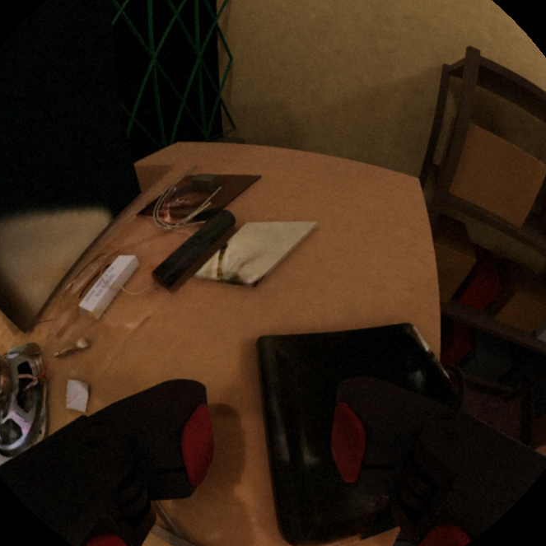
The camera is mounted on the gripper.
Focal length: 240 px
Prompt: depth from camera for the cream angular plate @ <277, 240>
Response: It's 24.8 centimetres away.

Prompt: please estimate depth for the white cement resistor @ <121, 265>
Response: Close to 20.9 centimetres.

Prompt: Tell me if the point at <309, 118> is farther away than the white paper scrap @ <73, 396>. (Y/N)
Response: Y

